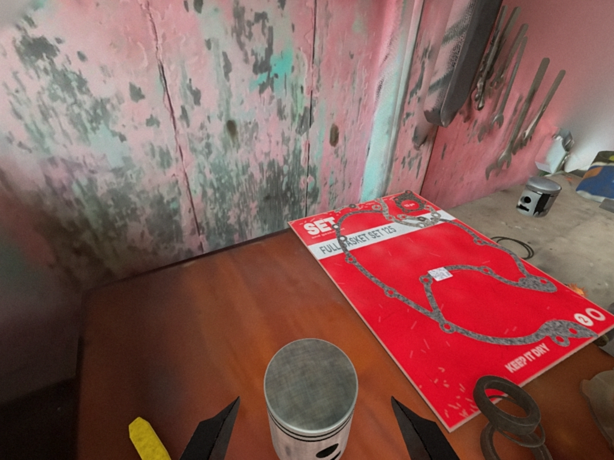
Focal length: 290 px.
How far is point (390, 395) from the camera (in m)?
0.23
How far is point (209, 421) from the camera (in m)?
0.14
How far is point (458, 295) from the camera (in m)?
0.32
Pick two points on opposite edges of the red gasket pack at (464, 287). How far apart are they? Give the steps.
Physical size ~ 29.8 cm
Endpoints: (393, 194), (534, 379)
Size in the image = sqrt((534 - 393)**2 + (379 - 194)**2) = 233 px
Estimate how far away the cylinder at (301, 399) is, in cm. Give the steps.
Physical size ~ 5.1 cm
Endpoints: (265, 399), (356, 399)
Size in the image = 356 - 265 = 91 px
Distance = focal length * physical size / size in the image = 290 * 5.1 / 91 = 16.3 cm
